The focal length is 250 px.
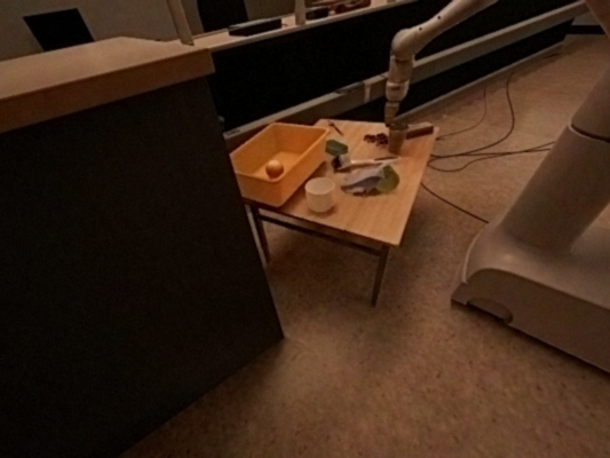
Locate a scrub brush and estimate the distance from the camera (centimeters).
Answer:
(340,160), 99.1 centimeters

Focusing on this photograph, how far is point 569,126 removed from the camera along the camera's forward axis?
2.230 feet

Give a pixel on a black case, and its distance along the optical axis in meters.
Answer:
(261,26), 1.201 meters

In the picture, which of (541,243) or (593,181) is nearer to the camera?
(593,181)

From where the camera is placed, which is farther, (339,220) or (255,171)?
(255,171)

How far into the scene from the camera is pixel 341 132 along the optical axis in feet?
4.13

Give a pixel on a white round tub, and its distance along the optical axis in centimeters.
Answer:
(316,189), 87.2 centimeters

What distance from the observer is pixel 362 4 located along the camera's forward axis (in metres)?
1.46

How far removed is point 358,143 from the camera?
1.16 metres

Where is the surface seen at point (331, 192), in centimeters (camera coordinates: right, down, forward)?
(8.2, -11.6, 79.5)

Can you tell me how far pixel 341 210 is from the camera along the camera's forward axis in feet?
2.75

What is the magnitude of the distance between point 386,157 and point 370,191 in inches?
8.54

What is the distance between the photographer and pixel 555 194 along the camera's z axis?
727mm

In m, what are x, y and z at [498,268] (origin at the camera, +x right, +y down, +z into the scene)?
(0.612, 0.123, 0.855)

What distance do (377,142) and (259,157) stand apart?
51.9 cm

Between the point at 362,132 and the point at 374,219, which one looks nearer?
the point at 374,219

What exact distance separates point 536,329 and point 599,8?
879 mm

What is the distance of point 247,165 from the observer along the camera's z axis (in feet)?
3.29

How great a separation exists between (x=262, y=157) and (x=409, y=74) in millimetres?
639

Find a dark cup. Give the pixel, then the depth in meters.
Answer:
[398,137], 1.013 meters

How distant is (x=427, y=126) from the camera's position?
45.11 inches
